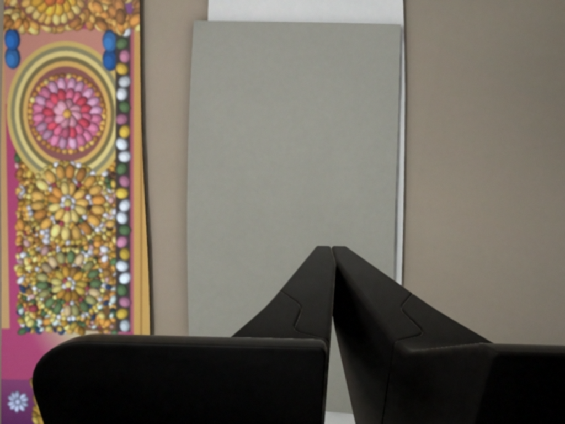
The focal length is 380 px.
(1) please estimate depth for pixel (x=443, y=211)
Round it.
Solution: about 25 cm
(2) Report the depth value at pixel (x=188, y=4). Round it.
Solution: about 25 cm
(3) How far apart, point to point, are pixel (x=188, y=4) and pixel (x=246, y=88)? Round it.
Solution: about 7 cm
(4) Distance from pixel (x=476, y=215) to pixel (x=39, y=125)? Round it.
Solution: about 30 cm
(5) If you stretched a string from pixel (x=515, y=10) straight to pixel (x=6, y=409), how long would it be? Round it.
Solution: about 44 cm
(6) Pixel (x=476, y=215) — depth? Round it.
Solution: about 25 cm
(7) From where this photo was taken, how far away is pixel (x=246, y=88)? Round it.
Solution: about 25 cm
